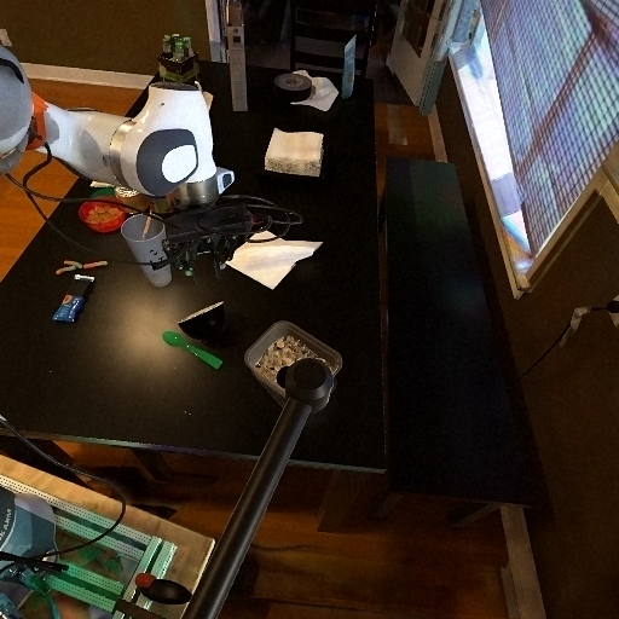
Need depth of the bench near (457, 385) from the camera.
a. 2.225 meters
b. 1.258 meters
b. 1.258 meters
Can you see whether the white napkin near (275, 254) or the bowl near (202, 328) is farther from the camera?
a. the bowl
b. the white napkin
b. the white napkin
Q: distance between the bowl near (202, 328) and the clear container near (313, 346)?
a. 0.242 meters
b. 0.162 meters
a. 0.242 meters
Say which is nearer to the lens: the spot at pixel (363, 369) or the bottle carrier near (168, 69).
a. the bottle carrier near (168, 69)
b. the spot at pixel (363, 369)
b. the spot at pixel (363, 369)
The bottle carrier near (168, 69) is how far from the bench near (457, 385)?
a. 2.940 meters
b. 1.604 meters
b. 1.604 meters
Can you tell me whether the spot at pixel (68, 398) or the spot at pixel (553, 395) is closer to the camera?
a. the spot at pixel (68, 398)
b. the spot at pixel (553, 395)
a. the spot at pixel (68, 398)
Report the depth value at the spot at pixel (133, 343).
a. 0.934 meters
b. 0.513 meters
a. 0.934 meters
